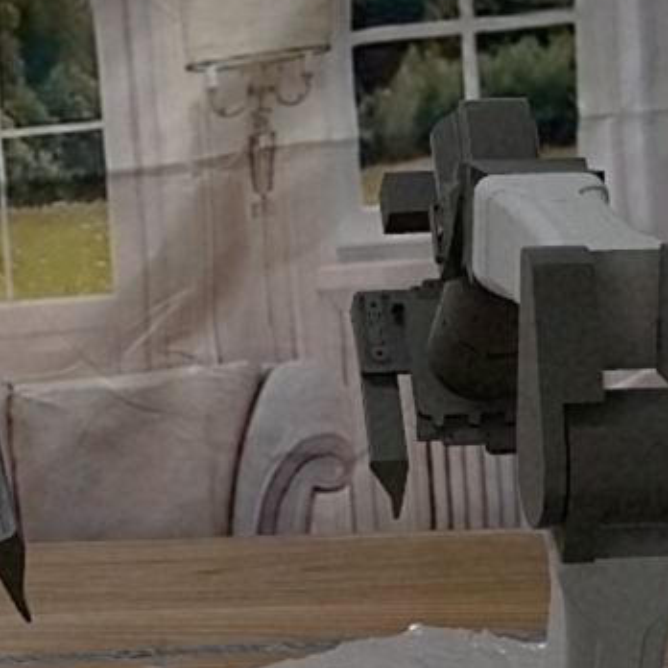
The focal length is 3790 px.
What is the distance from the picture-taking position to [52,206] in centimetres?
276.7

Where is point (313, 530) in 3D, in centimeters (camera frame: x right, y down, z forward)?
(-1.5, 14.9, 287.2)

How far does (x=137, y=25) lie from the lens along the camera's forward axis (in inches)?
108.21

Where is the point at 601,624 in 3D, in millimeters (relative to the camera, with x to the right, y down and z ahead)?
(121, 132, 1718)

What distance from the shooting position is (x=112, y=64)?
2752mm

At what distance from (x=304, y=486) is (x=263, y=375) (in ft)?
0.305

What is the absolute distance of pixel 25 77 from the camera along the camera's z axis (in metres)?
2.738

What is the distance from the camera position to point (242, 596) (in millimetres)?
2697

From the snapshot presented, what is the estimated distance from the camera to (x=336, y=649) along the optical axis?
8.405ft

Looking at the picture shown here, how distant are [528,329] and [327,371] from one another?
1.162 m

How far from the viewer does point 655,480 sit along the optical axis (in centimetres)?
167.5

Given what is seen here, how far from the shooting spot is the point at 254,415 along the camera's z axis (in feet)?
9.332

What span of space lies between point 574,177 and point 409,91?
0.950m

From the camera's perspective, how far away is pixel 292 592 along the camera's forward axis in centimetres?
270.7

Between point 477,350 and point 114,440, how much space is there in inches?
34.12

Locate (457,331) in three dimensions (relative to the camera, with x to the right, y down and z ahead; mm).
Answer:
(65, -1, 1995)
